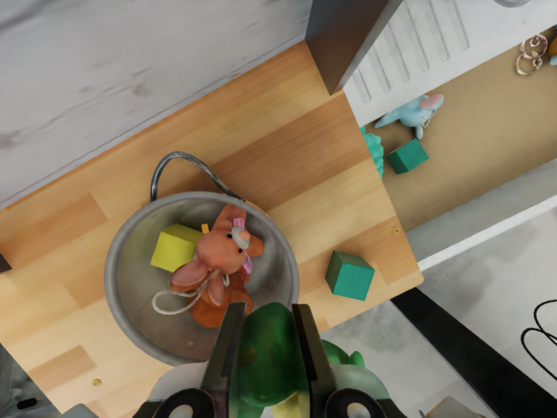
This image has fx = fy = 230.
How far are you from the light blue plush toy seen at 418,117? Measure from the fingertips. About 296 mm
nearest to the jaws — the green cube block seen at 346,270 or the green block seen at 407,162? The green cube block
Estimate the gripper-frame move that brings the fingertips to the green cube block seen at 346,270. 60 mm right, then 19 mm down, then 97 mm forward
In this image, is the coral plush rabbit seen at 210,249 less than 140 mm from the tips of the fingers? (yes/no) Yes
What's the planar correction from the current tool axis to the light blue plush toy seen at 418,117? 172 mm right, then 127 mm up
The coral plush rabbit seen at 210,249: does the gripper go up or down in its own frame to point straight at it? Up
